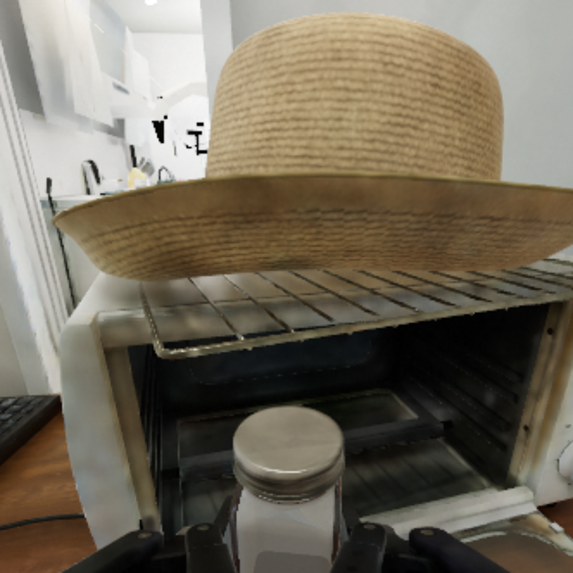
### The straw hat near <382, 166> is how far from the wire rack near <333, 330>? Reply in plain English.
I get 3.3in.

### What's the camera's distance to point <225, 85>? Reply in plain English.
8.9in from the camera.

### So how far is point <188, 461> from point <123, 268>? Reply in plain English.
I get 7.4in.

